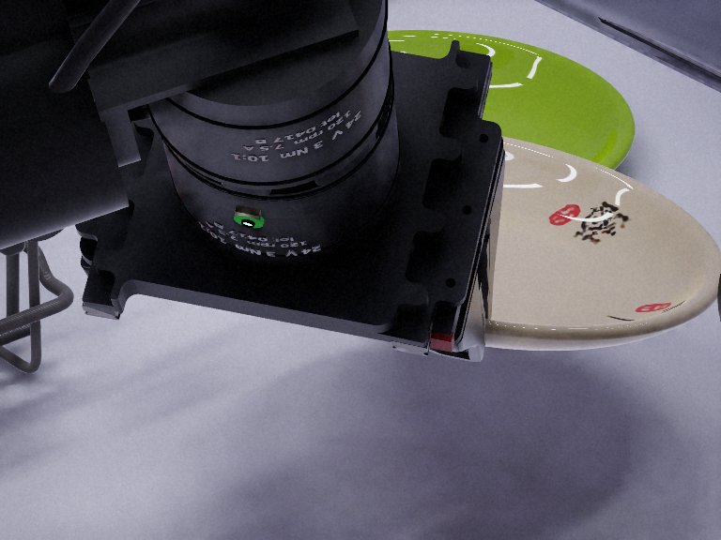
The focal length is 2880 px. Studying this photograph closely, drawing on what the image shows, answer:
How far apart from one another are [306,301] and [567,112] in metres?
0.395

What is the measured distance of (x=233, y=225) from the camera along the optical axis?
69.2 centimetres

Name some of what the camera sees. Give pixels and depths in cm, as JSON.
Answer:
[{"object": "grey wire dish rack", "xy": [16, 327], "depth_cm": 90.0}]

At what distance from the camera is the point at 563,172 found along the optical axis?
0.926m

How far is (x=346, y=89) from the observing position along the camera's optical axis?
62.9 centimetres

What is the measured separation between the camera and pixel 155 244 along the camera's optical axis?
2.357 feet

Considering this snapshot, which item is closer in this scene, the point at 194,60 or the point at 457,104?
the point at 194,60

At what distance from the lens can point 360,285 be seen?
2.335ft

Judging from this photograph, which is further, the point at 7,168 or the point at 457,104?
the point at 457,104

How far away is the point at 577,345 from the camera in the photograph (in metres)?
0.808

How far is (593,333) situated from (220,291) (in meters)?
0.136

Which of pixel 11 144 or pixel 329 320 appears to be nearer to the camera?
pixel 11 144

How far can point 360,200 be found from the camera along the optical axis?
69.1 cm

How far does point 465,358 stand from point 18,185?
0.217 m

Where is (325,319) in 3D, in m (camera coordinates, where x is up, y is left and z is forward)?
(-0.012, 0.009, 0.712)

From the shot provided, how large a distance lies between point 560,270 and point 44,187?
0.288m

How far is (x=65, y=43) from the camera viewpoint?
2.027 feet

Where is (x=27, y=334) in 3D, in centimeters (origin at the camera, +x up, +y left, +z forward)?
(-2.1, 10.7, 92.5)
